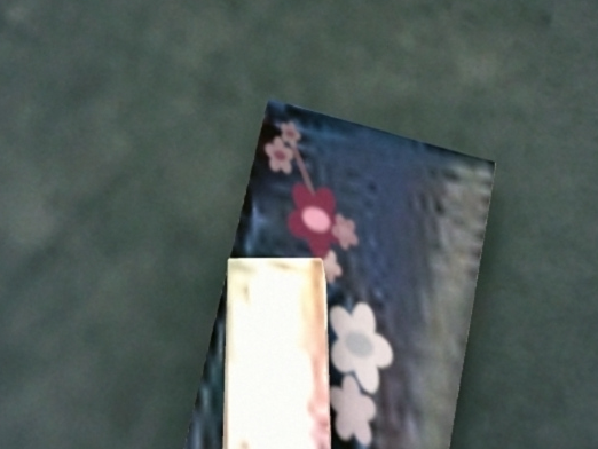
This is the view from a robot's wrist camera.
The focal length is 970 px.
What's the depth to the point at (378, 266)?
(A) 109 mm
(B) 209 mm
(B) 209 mm
From this vantage point, how far off is the point at (284, 384)?
(A) 189 mm
(B) 266 mm
(C) 374 mm
(D) 134 mm
(A) 189 mm
depth from camera for the point at (463, 314)
(A) 204 mm
(B) 342 mm
(A) 204 mm
Less than 90 mm between the lens and the point at (275, 225)?
(A) Yes
(B) No
(B) No
Give me the range from the camera to the point at (269, 124).
(A) 225 mm
(B) 348 mm
(A) 225 mm
What depth does the camera see the point at (280, 214) at?
(A) 59 mm
(B) 407 mm
(C) 214 mm
(D) 112 mm
(C) 214 mm
